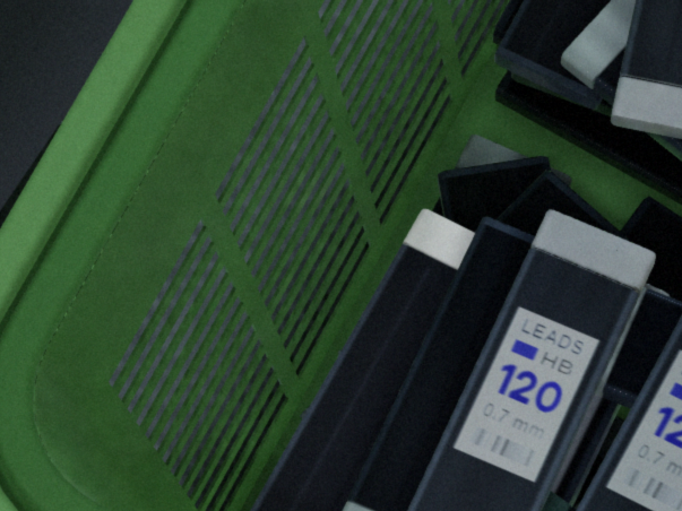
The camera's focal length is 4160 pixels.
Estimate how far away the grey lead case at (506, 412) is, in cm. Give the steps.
True span ≈ 3.2 cm
Opposite edges: (462, 392), (572, 442)
Span in the image = √((572 − 462)² + (442 − 392)²) = 121 px
Distance = focal length × true span ÷ span in the image = 4160 × 3.2 ÷ 121 = 110.0 cm
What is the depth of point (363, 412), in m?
1.120
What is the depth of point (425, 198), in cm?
119.0
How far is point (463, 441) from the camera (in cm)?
110.1
